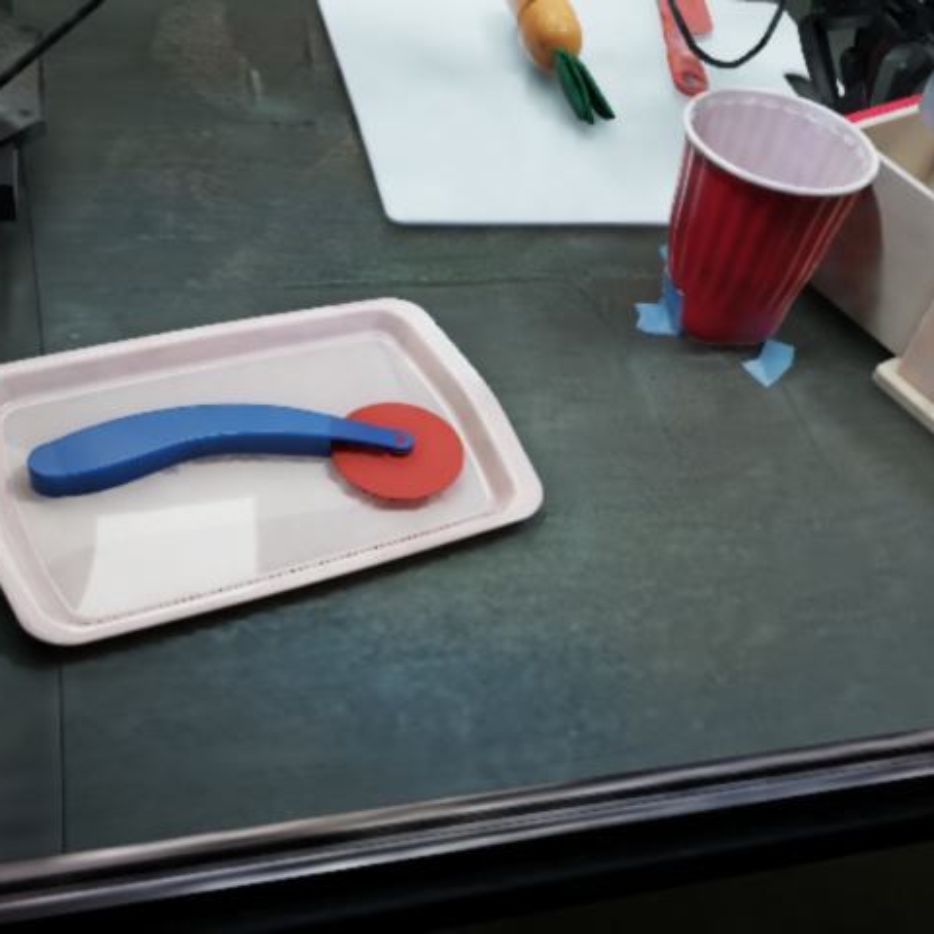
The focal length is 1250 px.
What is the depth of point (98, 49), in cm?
73.3
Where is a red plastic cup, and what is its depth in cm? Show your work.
Location: (736, 283)
Edge pixels: (692, 338), (800, 97)
Size in the image = sqrt((800 - 692)^2 + (338 - 97)^2) = 264 px
Actual size: about 13.5 cm
Depth = focal length * actual size / size in the image = 1250 * 13.5 / 264 = 63.9 cm
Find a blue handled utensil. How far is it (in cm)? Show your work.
Location: (415, 458)
Edge pixels: (31, 451), (465, 451)
Size in the image = 465 - 31 = 434 px
Actual size: about 17.8 cm
Depth = focal length * actual size / size in the image = 1250 * 17.8 / 434 = 51.3 cm
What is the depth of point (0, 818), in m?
0.412
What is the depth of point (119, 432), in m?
0.514
